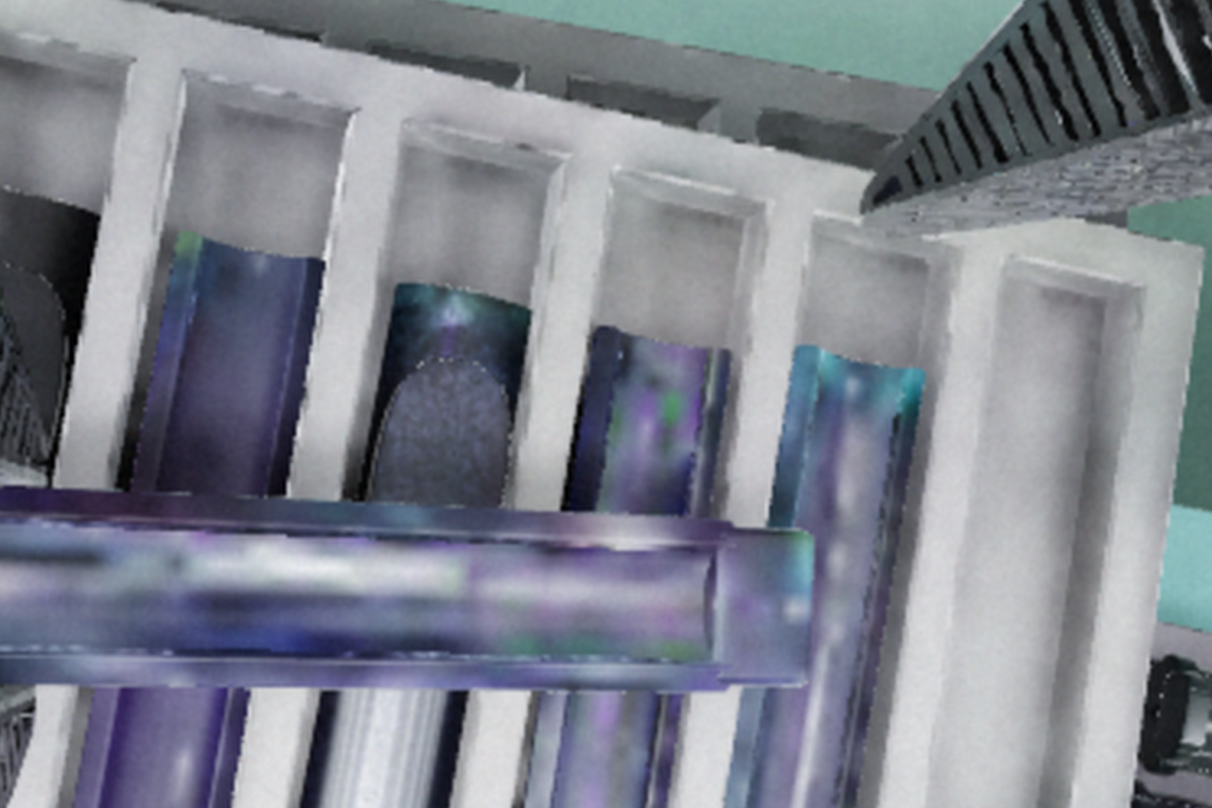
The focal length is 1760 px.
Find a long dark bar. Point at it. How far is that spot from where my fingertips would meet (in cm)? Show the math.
Where the fingertips would meet: at (2, 583), depth ~ 20.2 cm
Long dark bar: at (66, 558), depth ~ 20.1 cm
Forward = object depth - fingertip depth = 20.1 - 20.2 = -0.1 cm
Right of the fingertips ~ 0.8 cm
Down from the fingertips ~ -0.3 cm
Straight-line distance = sqrt(forward**2 + right**2 + down**2) = sqrt((-0.1)**2 + 0.8**2 + (-0.3)**2) = 0.9 cm
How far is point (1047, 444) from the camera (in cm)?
29.4
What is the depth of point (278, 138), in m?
0.268
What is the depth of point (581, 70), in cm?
28.5
